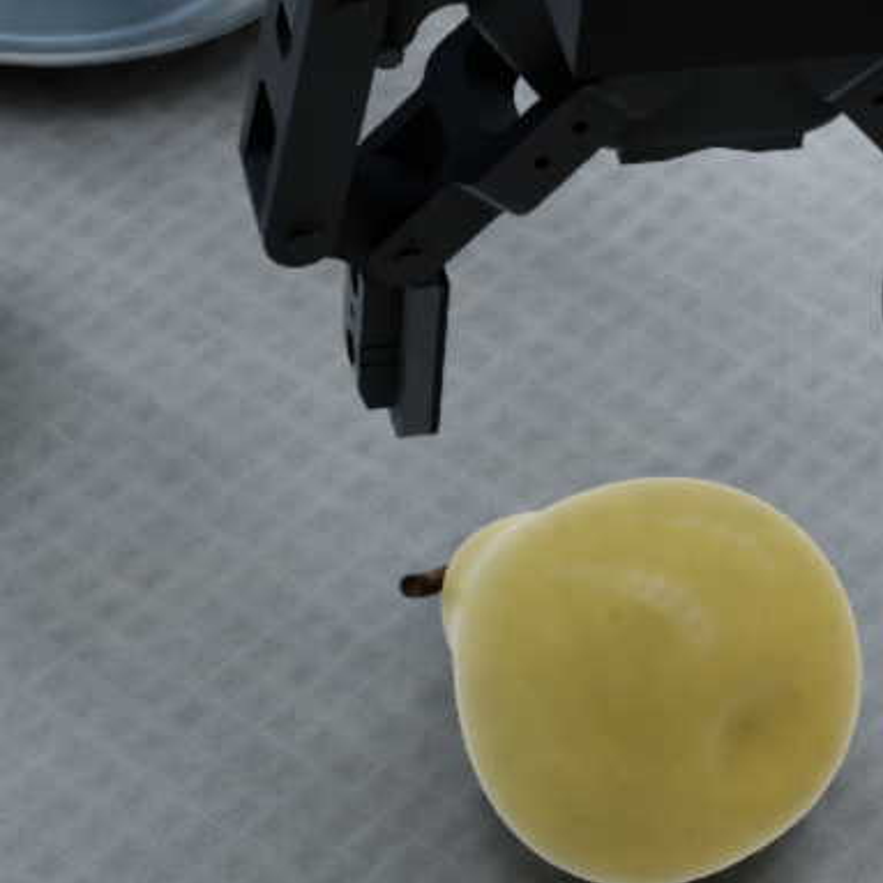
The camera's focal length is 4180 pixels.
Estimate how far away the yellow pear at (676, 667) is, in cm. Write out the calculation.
Actual span ≈ 7.4 cm
Edge pixels: (468, 753), (847, 597)
Span in pixels = sqrt((847 - 468)^2 + (753 - 597)^2) = 410 px
Depth = focal length * actual span / span in pixels = 4180 * 7.4 / 410 = 75.4 cm
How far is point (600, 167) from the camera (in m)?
0.930
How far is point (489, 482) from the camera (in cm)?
85.1
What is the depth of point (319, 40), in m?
0.644
